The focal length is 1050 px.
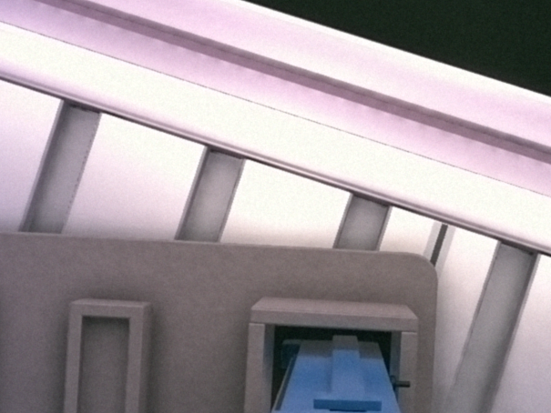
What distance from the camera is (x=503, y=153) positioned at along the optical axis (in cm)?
28.3

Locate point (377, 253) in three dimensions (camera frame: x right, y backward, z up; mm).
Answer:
(26, -267, -12)

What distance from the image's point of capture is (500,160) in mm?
283

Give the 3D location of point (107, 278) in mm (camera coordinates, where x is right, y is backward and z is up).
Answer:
(-43, -271, -19)

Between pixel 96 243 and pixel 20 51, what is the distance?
0.056 metres

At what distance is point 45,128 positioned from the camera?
0.915 ft

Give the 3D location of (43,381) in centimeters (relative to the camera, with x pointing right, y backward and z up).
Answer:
(-6.0, -27.2, -4.5)

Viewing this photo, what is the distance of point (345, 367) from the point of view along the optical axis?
0.203 m

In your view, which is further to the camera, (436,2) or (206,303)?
(436,2)

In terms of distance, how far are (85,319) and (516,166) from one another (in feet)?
0.397

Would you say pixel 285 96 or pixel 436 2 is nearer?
pixel 285 96

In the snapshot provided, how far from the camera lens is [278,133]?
0.902ft

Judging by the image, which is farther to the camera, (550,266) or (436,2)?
(436,2)

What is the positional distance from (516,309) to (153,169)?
0.102m

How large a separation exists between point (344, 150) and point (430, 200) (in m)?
0.026

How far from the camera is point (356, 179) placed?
10.77 inches

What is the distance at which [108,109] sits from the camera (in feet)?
0.913

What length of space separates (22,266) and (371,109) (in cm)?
10.2

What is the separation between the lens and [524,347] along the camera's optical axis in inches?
10.62

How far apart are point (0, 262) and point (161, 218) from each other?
1.69 inches

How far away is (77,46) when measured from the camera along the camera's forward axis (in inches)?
11.44
